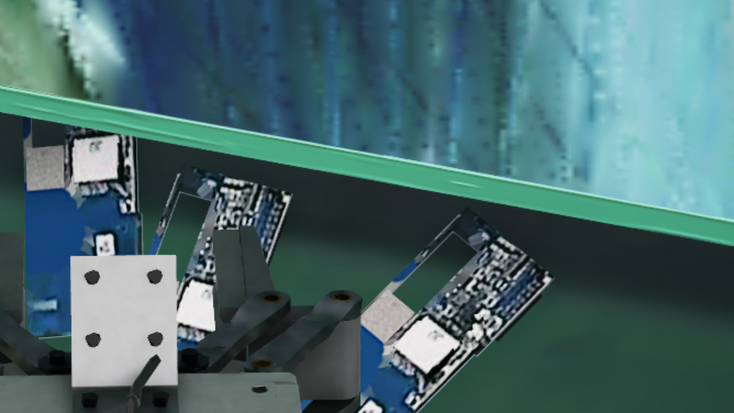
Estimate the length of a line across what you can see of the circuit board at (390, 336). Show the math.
True size ~ 3.5 cm
Endpoints: (363, 309), (441, 387)
Size in the image = sqrt((441 - 363)**2 + (387 - 309)**2) = 110 px
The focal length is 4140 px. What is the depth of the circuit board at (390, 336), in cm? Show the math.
Distance = focal length * true size / size in the image = 4140 * 3.5 / 110 = 131.7 cm
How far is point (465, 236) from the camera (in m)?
1.28
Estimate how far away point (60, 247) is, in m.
1.28
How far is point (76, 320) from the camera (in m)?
1.06
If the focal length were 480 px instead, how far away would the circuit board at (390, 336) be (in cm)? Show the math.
Distance = focal length * true size / size in the image = 480 * 3.5 / 110 = 15.3 cm
